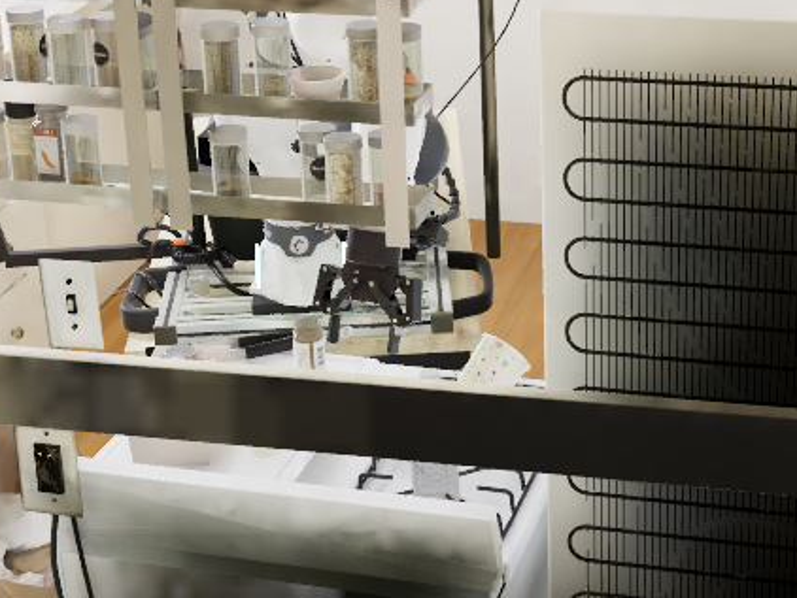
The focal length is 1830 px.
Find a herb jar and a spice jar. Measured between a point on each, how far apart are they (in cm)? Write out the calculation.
Herb jar: pixel (221, 80), depth ≈ 207.2 cm
Spice jar: pixel (340, 183), depth ≈ 208.6 cm
Gap across the image ≈ 17.8 cm
Depth gap = 208.6 − 207.2 = 1.4 cm
Total distance = √(gap across the image² + depth gap²) = √(17.8² + 1.4²) = 17.9 cm
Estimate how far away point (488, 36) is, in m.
3.233
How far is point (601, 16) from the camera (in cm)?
198.5
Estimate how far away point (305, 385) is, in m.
2.180
